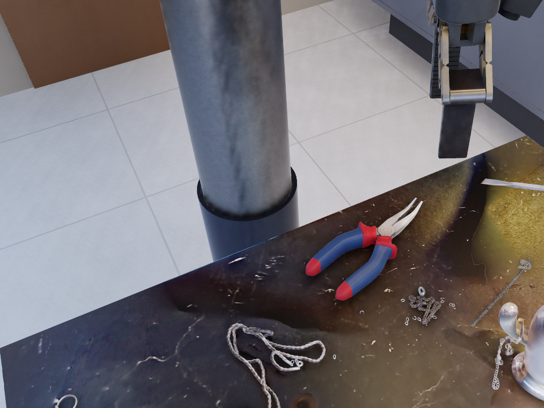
1. Tell me the distance from the viewpoint to the thin silver chain at (523, 261). Tell me briefly.
56.8 centimetres, roughly.
2. Give the depth of the silver bracelet at (512, 351) relative to the camera. Tell me briefly.
The camera is 49.5 centimetres from the silver bracelet at (512, 351).
3. How far does the silver rope chain at (276, 365) lie from the point of view of this shot? Tell me briefly.
Depth: 49.3 centimetres.
